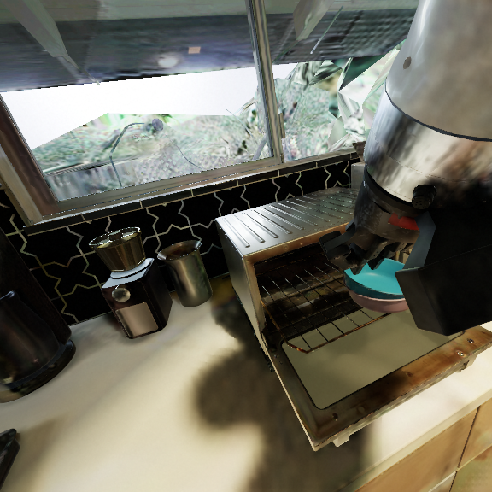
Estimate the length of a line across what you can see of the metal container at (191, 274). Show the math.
Real span ≈ 21.3 cm
Opposite edges: (175, 243), (205, 302)
Span in the image = √((205 − 175)² + (302 − 243)²) = 66 px
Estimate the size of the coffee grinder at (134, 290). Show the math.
Real span ≈ 29.0 cm
Opposite edges: (110, 232), (152, 333)
Span in the image = √((152 − 110)² + (333 − 232)²) = 109 px
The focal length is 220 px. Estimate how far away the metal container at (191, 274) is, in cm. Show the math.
Depth = focal length × real span ÷ span in the image = 220 × 21.3 ÷ 66 = 71.0 cm
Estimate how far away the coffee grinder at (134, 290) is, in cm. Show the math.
Depth = focal length × real span ÷ span in the image = 220 × 29.0 ÷ 109 = 58.5 cm
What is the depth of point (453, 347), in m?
0.355
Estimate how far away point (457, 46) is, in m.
0.083
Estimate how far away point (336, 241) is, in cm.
22.5
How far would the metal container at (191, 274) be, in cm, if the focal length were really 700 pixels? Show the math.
Depth = focal length × real span ÷ span in the image = 700 × 21.3 ÷ 66 = 225.9 cm
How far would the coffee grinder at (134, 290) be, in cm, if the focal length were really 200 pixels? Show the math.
Depth = focal length × real span ÷ span in the image = 200 × 29.0 ÷ 109 = 53.2 cm
